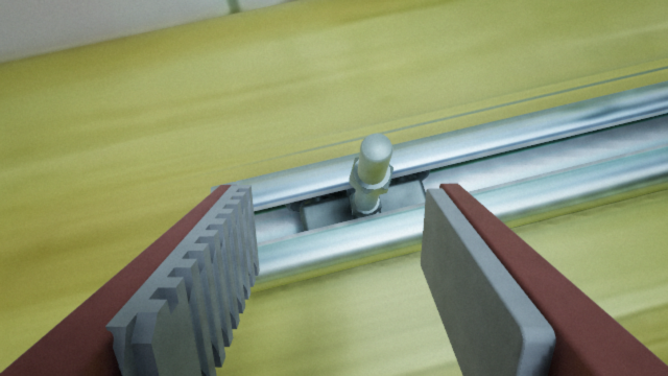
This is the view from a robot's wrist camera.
How distant is the spot at <543, 182> from the spot at <582, 238> (centimeters)? A rough figure will do. Say it as you would aloud.
Answer: Six centimetres
If I'm looking through this camera, how far away is the spot at <73, 253> (centimeters)? A rough figure will do. Say it as you would aloud.
Answer: Twenty centimetres
How far off is the spot at <543, 182> from whoever took this picture (centimeters)? A rough figure will do. Say it as you would aloud.
Answer: Seventeen centimetres
